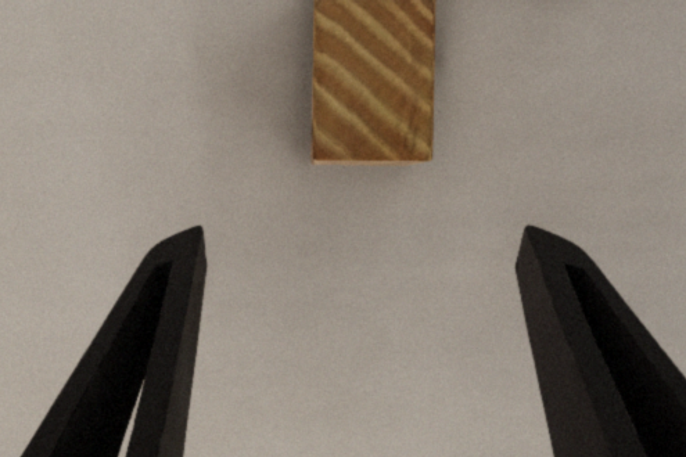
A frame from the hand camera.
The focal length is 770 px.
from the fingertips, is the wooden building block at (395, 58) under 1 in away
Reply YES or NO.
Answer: NO
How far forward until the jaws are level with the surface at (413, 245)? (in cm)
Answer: Roughly 7.4 cm.
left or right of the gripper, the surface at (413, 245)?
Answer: Should be right.
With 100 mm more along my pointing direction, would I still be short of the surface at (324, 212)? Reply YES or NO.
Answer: NO
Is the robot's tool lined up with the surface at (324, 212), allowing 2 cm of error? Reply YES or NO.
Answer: NO
